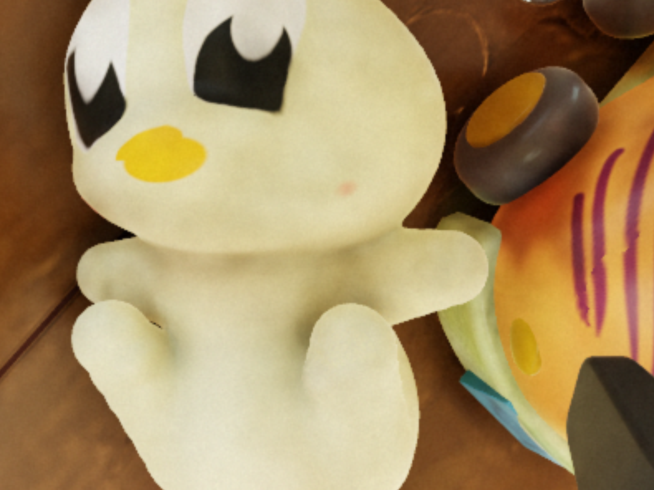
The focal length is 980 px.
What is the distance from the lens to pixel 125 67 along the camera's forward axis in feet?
0.44

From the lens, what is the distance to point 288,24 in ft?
0.43

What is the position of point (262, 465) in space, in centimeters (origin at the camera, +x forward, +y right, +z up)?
(14.9, -1.0, -3.3)

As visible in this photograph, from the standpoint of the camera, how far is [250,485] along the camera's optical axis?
0.494ft

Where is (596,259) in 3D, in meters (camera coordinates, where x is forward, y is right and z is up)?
(0.163, 0.043, -0.002)

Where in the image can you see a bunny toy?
(300,436)

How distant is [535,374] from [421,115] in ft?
0.19

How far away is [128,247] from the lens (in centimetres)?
16.8

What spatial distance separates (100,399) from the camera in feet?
0.60

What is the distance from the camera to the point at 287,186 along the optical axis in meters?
0.13

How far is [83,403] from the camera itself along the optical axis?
18.3 cm

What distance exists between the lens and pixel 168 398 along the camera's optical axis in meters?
0.15
